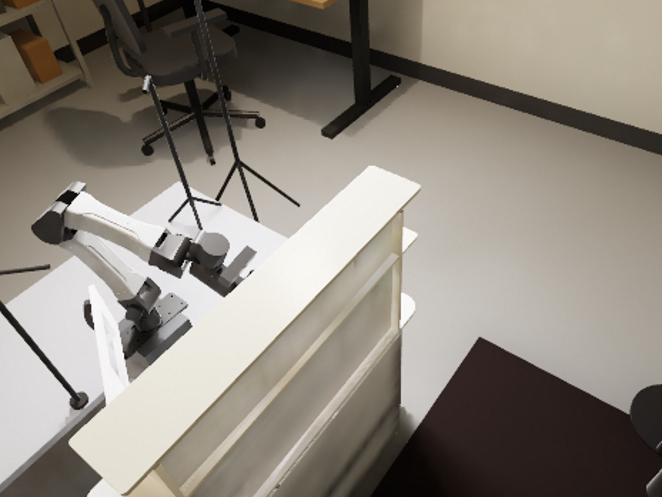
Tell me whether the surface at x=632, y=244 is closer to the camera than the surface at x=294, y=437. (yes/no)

No.

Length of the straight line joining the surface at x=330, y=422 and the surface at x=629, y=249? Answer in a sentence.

distance from the surface at x=330, y=422 to the surface at x=629, y=249 is roughly 5.2 feet

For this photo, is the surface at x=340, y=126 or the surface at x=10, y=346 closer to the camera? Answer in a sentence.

Looking at the surface at x=340, y=126 and the surface at x=10, y=346, what sits nearer the lens is the surface at x=10, y=346.

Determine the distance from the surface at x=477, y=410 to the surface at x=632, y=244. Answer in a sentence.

The distance from the surface at x=477, y=410 to the surface at x=632, y=244 is 3.3 feet.

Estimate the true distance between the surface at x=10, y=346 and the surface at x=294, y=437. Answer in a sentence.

As the crow flies, the surface at x=10, y=346 to the surface at x=294, y=437 is 3.0 feet.

